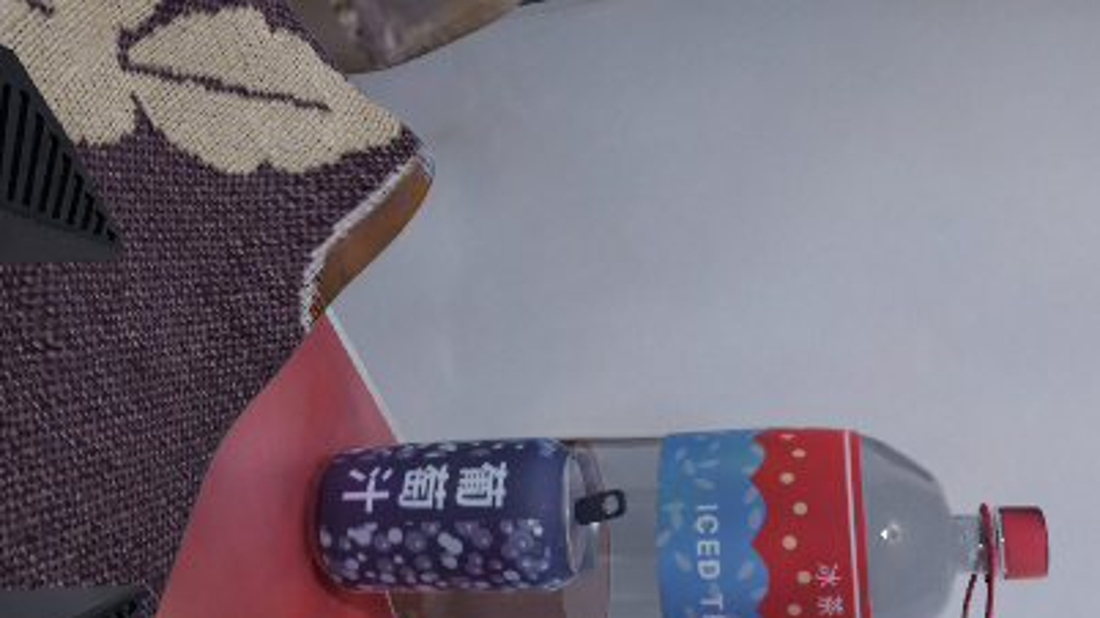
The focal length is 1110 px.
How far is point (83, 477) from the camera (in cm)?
32.1
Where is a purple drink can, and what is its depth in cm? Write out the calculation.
Pixel: (499, 512)
Edge pixels: (309, 517), (623, 512)
Size in the image = sqrt((623 - 309)^2 + (517 - 512)^2) = 314 px
Actual size: about 13.2 cm
Distance from the camera = focal length * actual size / size in the image = 1110 * 13.2 / 314 = 46.7 cm
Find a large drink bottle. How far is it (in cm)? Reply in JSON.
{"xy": [857, 534], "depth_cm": 45.6}
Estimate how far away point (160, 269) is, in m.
0.36
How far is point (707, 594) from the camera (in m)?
0.47
